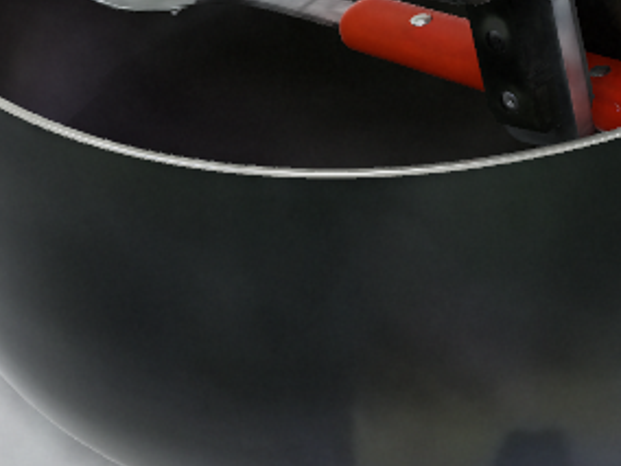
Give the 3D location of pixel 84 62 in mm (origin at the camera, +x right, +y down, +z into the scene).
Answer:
(-55, -41, 1157)

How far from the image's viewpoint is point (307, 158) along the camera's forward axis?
1.132 m

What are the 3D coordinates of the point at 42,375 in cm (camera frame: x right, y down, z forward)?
(-5.7, 3.0, 102.1)

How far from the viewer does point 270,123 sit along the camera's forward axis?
1.145 m

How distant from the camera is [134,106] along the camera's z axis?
1.156 metres

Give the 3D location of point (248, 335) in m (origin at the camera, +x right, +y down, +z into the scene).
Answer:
(-0.013, 0.021, 0.977)

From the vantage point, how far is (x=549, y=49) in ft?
3.223

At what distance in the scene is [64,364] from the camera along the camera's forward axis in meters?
1.011

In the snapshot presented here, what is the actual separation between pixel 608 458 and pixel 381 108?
173 millimetres

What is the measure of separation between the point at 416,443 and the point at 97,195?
0.084 m

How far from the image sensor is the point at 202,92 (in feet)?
3.801

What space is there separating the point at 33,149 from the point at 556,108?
4.25 inches

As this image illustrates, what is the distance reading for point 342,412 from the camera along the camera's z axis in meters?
0.983

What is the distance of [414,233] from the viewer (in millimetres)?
954

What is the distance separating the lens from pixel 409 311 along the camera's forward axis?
96.6 centimetres
